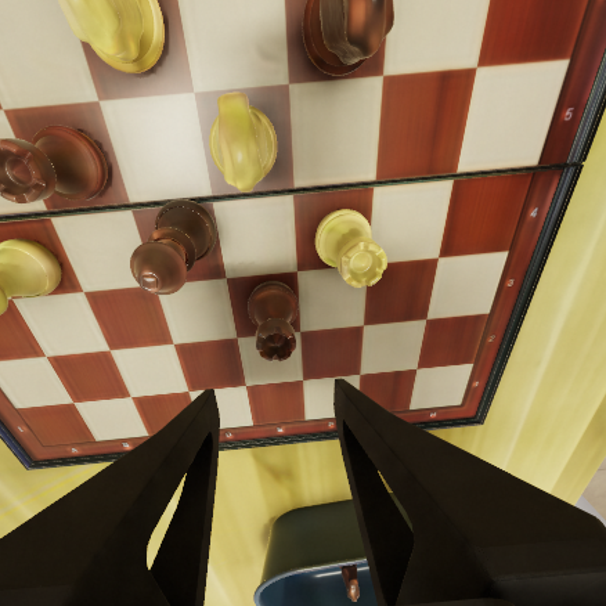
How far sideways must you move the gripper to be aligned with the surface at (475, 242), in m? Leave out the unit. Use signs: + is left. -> -0.099
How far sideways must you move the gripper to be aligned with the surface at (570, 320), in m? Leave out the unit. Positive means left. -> -0.200
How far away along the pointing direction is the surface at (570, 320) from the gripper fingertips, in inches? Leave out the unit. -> 3.7
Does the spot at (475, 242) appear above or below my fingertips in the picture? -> above
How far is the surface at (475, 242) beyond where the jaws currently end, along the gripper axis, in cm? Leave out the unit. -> 6.6
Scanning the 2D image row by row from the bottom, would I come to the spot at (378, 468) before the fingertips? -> yes
